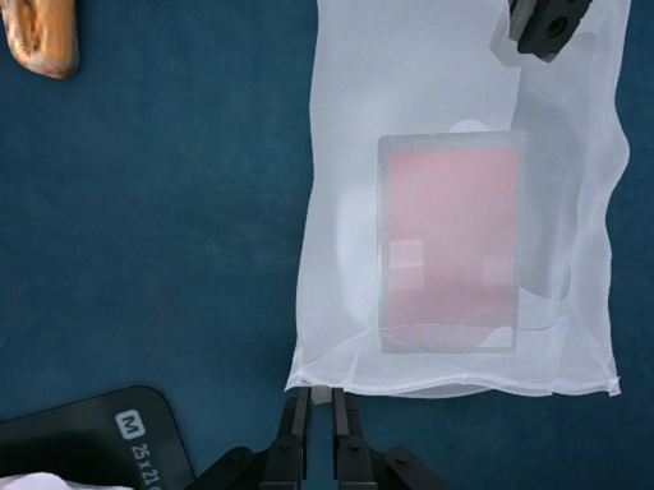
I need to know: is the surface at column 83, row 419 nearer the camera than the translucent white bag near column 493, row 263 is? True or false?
false
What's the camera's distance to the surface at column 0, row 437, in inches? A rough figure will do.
Close to 7 inches.
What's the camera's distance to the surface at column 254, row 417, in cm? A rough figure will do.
It's about 18 centimeters away.
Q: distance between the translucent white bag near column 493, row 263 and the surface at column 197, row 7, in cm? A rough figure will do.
21 centimeters or so.
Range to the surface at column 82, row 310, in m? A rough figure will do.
Around 0.18 meters.
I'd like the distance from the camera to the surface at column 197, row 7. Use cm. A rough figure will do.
16 centimeters or so.
